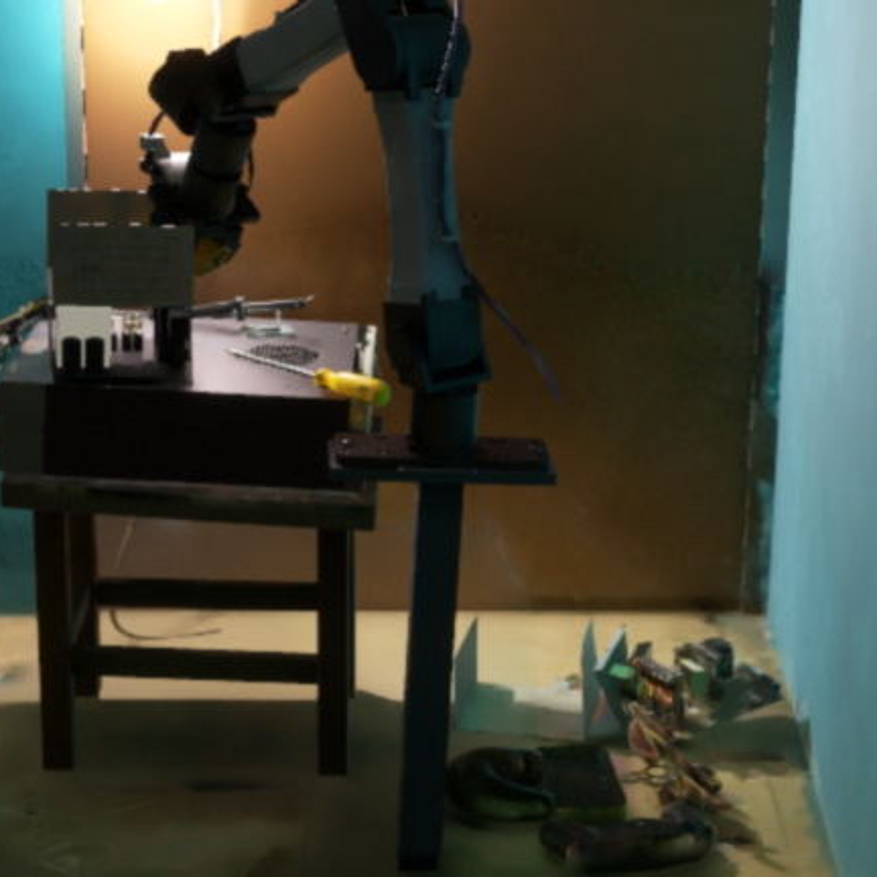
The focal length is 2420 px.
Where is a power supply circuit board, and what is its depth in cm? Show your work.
Position in the image: (672, 697)
Opposite edges: (694, 641), (719, 724)
Size in pixels = √((719 - 694)² + (724 - 641)²) = 87 px
Real size ≈ 9.8 cm
Depth = focal length · real size / size in pixels = 2420 · 9.8 / 87 = 272.6 cm
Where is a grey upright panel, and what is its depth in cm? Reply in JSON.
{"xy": [471, 709], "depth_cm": 276.9}
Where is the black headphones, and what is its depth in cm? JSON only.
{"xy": [500, 790], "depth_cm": 248.3}
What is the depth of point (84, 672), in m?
2.564
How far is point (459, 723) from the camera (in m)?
2.730
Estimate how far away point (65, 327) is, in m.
2.472
